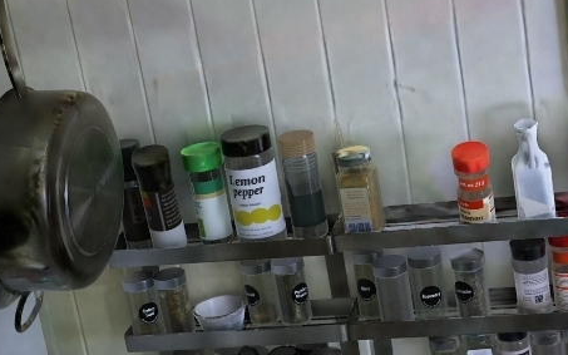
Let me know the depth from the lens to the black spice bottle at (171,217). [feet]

6.1

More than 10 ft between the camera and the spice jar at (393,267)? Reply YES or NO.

NO

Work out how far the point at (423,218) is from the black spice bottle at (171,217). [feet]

1.1

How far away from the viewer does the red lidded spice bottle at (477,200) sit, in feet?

5.7

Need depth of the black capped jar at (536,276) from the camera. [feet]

5.8

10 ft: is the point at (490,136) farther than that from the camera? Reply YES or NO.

NO

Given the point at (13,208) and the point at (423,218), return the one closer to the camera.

point at (13,208)

